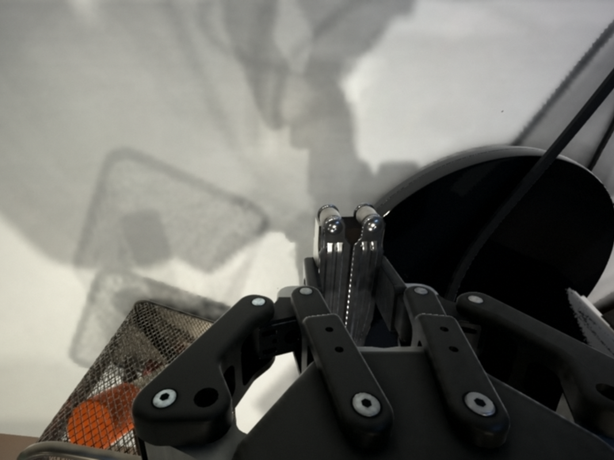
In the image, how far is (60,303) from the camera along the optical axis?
0.210 metres

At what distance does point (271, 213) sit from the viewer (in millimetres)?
199

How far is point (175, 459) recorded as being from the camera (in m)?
0.073

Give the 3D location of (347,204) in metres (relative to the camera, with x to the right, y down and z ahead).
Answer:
(0.025, -0.016, 0.203)

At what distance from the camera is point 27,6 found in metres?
0.137

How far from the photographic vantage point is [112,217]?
0.613 feet

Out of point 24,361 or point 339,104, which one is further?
point 24,361

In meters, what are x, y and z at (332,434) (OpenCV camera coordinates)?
(0.005, 0.045, 0.070)

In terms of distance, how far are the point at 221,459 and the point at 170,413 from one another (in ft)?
0.050

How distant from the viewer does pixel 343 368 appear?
80 mm

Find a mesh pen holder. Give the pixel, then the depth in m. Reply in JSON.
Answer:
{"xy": [49, 445], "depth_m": 0.116}

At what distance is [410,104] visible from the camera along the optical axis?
180 mm

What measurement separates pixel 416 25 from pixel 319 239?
0.391ft

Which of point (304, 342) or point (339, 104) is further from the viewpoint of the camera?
point (339, 104)

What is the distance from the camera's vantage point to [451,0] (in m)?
0.159

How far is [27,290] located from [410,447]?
0.820 feet

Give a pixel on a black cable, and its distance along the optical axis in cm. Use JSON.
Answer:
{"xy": [587, 110], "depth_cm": 16.9}

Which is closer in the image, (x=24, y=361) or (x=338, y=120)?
(x=338, y=120)

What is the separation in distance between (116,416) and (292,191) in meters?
0.148
